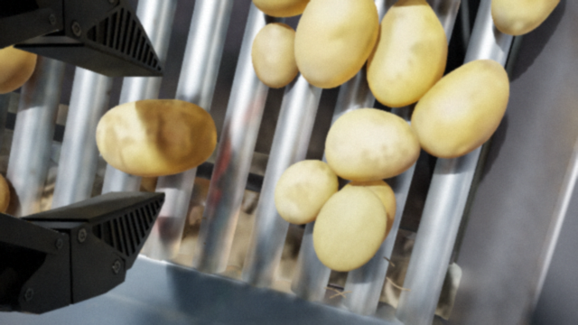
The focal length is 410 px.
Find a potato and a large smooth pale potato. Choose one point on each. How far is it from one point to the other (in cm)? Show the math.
Potato: pixel (360, 147), depth ≈ 18.9 cm
Large smooth pale potato: pixel (337, 41), depth ≈ 18.3 cm
Difference in the image plane ≈ 4.9 cm
Depth difference = 18.9 − 18.3 = 0.6 cm
Distance = √(difference in the image plane² + depth difference²) = √(4.9² + 0.6²) = 4.9 cm
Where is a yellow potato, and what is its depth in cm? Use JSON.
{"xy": [181, 132], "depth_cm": 20.3}
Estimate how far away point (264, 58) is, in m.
0.213
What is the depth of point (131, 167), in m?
0.212
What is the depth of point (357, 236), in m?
0.188
